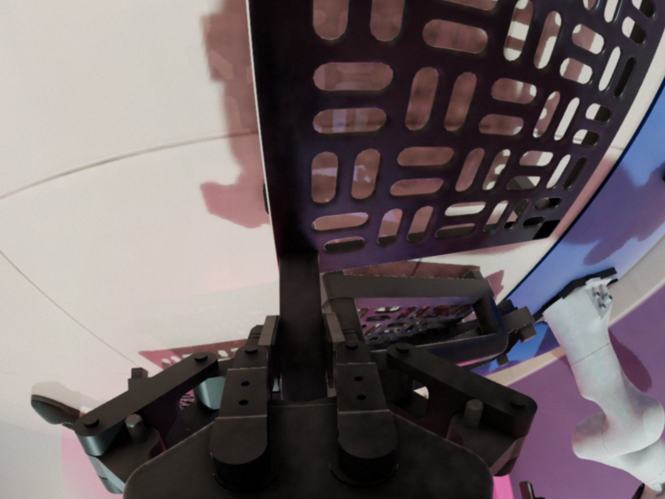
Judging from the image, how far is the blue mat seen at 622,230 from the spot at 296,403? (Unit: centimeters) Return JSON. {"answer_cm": 63}
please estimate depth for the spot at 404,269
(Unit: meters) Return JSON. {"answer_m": 0.33}
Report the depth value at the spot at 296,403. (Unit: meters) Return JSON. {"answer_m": 0.08}
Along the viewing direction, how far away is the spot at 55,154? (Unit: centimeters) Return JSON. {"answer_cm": 13}
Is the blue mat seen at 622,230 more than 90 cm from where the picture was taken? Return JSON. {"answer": false}
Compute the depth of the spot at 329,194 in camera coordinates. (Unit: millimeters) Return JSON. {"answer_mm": 220}
